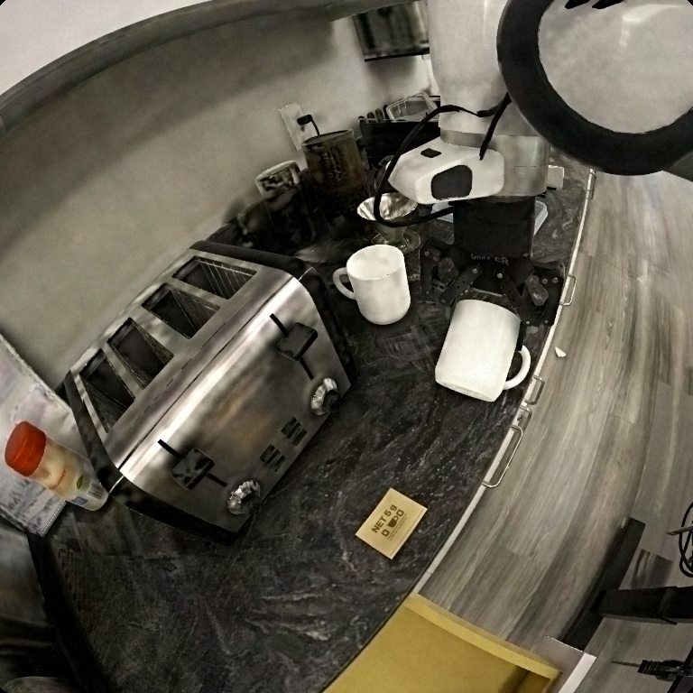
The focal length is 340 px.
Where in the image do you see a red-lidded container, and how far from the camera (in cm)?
[40,451], 29.8 cm

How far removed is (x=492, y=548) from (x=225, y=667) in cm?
98.6

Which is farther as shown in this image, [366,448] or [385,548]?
[366,448]

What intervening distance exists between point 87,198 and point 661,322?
2235mm

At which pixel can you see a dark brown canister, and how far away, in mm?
(325,168), 538 mm

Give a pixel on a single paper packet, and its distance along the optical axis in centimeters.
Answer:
(391, 536), 29.4 centimeters

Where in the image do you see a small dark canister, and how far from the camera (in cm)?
[292,219], 63.2 cm

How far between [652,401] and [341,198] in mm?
1490

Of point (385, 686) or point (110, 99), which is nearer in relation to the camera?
point (385, 686)

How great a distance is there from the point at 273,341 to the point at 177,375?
8.8 cm

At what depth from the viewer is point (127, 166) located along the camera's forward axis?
434 mm

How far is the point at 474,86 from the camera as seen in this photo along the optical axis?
0.16m

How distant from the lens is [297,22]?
0.52m

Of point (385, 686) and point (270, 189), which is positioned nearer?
point (385, 686)

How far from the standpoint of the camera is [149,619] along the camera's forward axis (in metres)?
0.27

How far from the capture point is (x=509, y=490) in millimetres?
1024

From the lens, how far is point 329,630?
245mm

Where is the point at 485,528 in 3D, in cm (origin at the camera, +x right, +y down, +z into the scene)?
(47.9, 62.4, 96.5)

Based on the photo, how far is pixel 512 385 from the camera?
1.122 feet

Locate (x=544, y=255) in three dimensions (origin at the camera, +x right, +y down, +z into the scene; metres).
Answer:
(0.338, -0.155, 0.489)

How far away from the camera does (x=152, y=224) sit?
20.39 inches
